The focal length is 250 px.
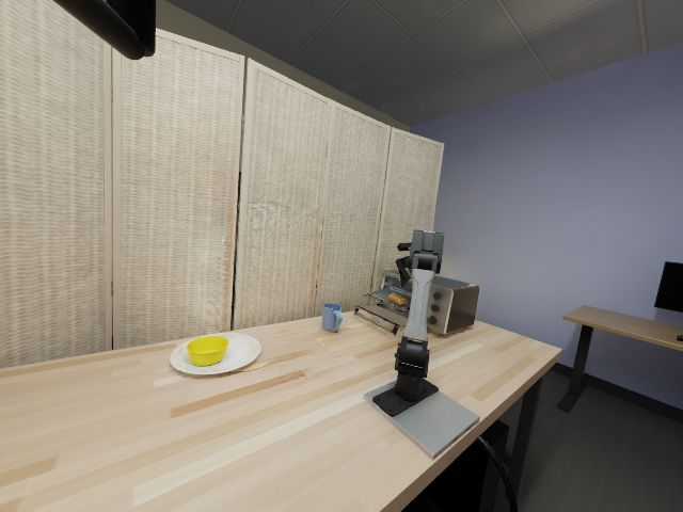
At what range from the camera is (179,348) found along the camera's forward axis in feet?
2.557

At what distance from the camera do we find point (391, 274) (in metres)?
1.349

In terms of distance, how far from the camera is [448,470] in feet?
3.589

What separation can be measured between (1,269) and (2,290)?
0.179 ft

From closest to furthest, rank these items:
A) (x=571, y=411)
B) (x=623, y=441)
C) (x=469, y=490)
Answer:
(x=469, y=490) < (x=623, y=441) < (x=571, y=411)

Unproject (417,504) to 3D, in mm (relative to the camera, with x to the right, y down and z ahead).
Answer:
(324, 1054, 1063)

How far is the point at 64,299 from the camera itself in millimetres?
750

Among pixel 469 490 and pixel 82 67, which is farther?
pixel 469 490

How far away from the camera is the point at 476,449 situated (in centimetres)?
100.3

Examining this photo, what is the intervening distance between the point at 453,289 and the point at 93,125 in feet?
4.596

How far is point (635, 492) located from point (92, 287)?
104.68 inches

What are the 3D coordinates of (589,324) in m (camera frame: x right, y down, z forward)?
(1.754, 0.487, 1.768)

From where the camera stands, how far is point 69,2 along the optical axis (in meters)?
0.106

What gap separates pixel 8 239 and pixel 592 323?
2.882 m

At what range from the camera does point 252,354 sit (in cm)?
79.1

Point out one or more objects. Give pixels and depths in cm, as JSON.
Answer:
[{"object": "white plate", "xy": [247, 345], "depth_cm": 85.7}, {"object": "blue mug", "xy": [332, 322], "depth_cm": 104.2}, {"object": "yellow dish", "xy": [205, 356], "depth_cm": 70.9}]

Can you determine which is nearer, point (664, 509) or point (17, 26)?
point (17, 26)

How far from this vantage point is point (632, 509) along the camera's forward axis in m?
1.220
